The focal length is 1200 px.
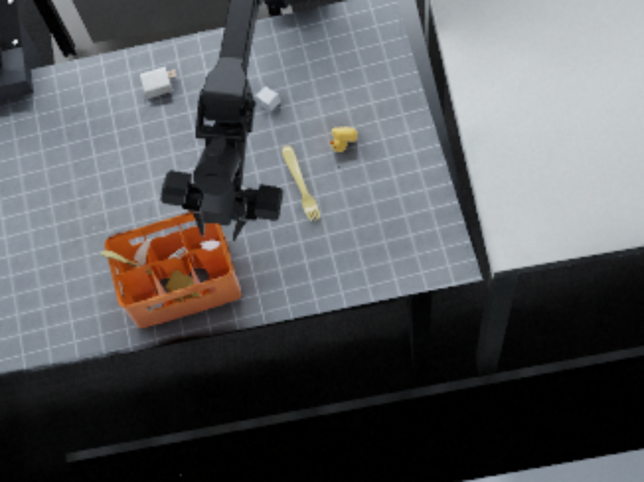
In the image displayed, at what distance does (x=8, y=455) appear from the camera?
2774mm

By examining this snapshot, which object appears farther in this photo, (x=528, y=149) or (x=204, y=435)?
(x=204, y=435)

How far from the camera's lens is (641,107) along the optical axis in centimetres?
212.9

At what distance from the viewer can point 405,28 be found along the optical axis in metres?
2.267

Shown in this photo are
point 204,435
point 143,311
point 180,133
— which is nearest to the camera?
point 143,311

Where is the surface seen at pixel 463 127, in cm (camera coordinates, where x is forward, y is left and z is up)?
(214.4, -24.9, 20.1)

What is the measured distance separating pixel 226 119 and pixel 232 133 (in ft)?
0.080

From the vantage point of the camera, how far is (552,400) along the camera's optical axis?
8.930 ft

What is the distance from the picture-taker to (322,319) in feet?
9.302

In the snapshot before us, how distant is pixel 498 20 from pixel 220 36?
52.1 centimetres

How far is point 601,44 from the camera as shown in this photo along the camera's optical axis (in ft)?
7.156

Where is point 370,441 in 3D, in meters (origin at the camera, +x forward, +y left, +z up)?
(2.719, -0.110, -0.455)

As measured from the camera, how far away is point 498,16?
221.9 cm

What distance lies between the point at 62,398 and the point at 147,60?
935 mm

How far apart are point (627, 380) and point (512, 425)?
27.7cm

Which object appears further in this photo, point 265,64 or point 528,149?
point 265,64

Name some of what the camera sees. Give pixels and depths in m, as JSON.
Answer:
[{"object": "yellow fork", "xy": [311, 200], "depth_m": 2.147}]

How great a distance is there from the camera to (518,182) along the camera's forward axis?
2.096m
